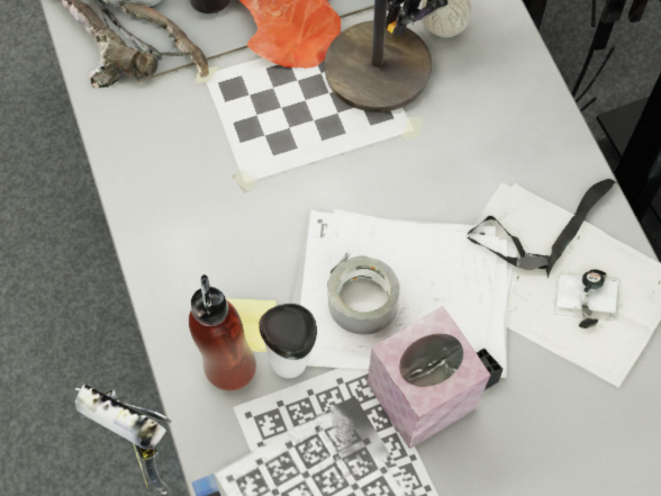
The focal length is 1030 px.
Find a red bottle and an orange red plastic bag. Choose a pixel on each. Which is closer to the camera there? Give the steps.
Red bottle: at (215, 343), depth: about 129.3 cm
Orange red plastic bag: at (291, 0), depth: about 167.4 cm
Comparison: 129.3 < 167.4
Closer to the camera: red bottle
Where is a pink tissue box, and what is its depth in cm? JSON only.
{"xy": [407, 371], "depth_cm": 132.4}
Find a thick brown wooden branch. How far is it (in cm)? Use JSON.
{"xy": [121, 57], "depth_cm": 162.9}
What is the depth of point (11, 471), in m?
2.19
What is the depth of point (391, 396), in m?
1.37
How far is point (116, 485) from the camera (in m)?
2.17
